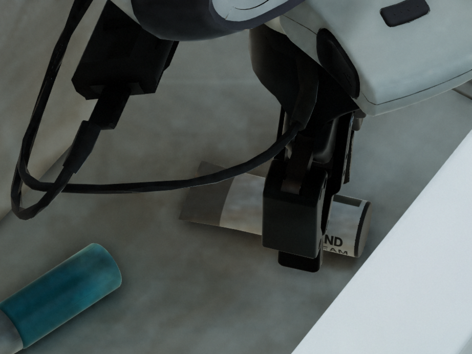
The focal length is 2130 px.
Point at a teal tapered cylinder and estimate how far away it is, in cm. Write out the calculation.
Pixel: (19, 315)
Opposite edges: (12, 294), (40, 338)
Apparent size = √((40 - 12)² + (338 - 294)²) = 52 px
Real size ≈ 2.7 cm
Depth = focal length × real size / apparent size = 2130 × 2.7 / 52 = 110.6 cm
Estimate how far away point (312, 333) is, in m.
0.78
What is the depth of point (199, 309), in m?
1.10
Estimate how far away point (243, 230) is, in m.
1.11
